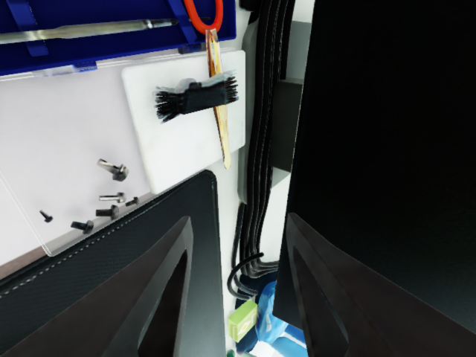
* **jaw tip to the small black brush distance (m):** 0.064
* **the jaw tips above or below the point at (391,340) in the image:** above
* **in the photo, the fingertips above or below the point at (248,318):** above
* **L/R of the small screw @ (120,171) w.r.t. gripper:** left
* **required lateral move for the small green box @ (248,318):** right
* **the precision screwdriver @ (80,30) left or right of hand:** left
